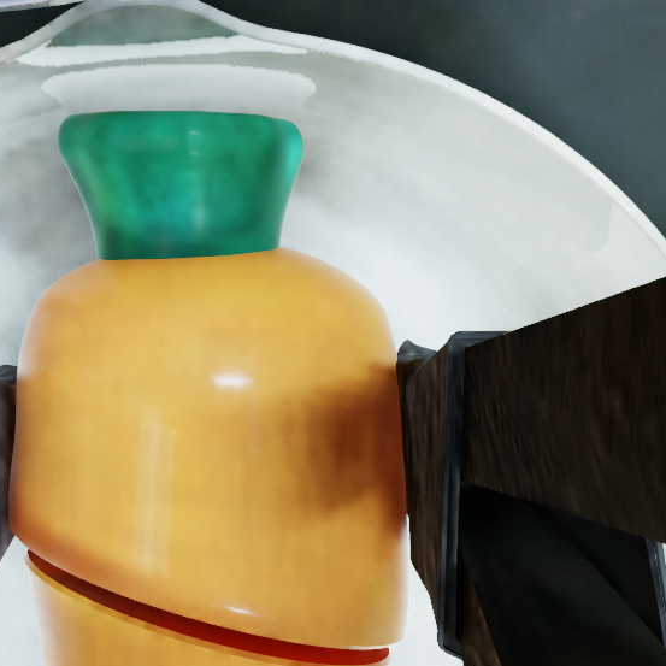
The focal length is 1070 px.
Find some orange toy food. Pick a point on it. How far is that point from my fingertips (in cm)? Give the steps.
Where the fingertips would meet: at (218, 399), depth ≈ 10.5 cm
Orange toy food: at (171, 407), depth ≈ 8.0 cm
Forward = object depth − fingertip depth = 8.0 − 10.5 = -2.5 cm
Right of the fingertips ≈ -0.1 cm
Down from the fingertips ≈ -0.1 cm
Straight-line distance = √(forward² + right² + down²) = √((-2.5)² + (-0.1)² + (-0.1)²) = 2.5 cm
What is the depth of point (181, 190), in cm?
8.5
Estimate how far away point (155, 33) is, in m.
0.089
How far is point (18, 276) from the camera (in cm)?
11.8
